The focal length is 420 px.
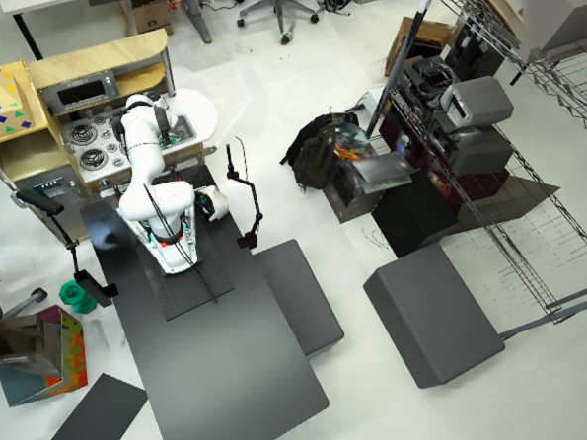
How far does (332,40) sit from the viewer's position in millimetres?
3548

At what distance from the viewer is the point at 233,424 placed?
1.563 metres

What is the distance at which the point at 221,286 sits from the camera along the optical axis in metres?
1.775

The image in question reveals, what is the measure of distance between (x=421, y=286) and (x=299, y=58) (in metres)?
2.099

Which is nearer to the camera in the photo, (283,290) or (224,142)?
(283,290)

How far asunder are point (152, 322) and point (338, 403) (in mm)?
1172

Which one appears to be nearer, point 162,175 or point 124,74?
point 124,74

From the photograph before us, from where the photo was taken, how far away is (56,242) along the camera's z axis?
2512 millimetres

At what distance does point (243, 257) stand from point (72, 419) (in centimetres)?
124.6

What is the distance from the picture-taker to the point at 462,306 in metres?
2.293

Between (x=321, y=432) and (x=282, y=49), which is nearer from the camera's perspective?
(x=321, y=432)

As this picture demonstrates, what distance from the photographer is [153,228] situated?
5.211 feet

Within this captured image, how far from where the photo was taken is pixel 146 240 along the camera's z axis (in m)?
1.799

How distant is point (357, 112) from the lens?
3.230 meters

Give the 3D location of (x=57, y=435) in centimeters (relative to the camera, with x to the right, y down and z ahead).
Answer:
(-116.2, 106.2, 208.1)

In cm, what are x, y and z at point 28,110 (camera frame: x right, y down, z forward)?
(-102.7, -42.2, 163.5)

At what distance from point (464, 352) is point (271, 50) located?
2616 millimetres
